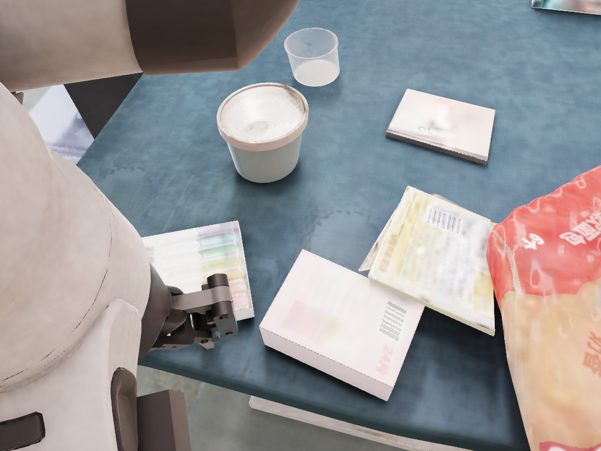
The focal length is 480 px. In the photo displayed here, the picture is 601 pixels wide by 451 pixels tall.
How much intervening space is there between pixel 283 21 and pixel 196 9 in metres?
0.038

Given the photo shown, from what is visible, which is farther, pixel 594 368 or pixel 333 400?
pixel 333 400

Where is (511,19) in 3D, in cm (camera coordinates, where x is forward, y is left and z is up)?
(60.2, -26.3, 25.6)

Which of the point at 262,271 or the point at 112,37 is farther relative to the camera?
the point at 262,271

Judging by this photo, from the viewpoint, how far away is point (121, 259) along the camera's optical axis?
0.177 meters

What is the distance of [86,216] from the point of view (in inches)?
6.23

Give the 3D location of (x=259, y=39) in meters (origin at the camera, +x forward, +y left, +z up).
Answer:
(0.155, 0.013, 0.060)

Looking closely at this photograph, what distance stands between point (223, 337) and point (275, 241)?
0.318ft

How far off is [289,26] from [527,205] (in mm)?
414

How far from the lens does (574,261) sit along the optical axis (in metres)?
0.314

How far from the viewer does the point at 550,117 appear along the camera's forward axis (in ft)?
1.616

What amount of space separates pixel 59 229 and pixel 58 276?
0.015m

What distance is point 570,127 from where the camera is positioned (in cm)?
48.2

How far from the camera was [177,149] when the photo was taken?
50.9 centimetres

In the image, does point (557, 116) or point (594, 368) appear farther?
point (557, 116)

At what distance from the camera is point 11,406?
6.39 inches

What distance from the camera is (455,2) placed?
0.636m

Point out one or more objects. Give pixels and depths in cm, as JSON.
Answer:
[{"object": "clear round cup", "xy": [317, 52], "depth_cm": 57.4}, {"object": "pink box", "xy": [321, 293], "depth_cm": 34.9}, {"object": "flat pack", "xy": [448, 125], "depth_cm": 48.8}]
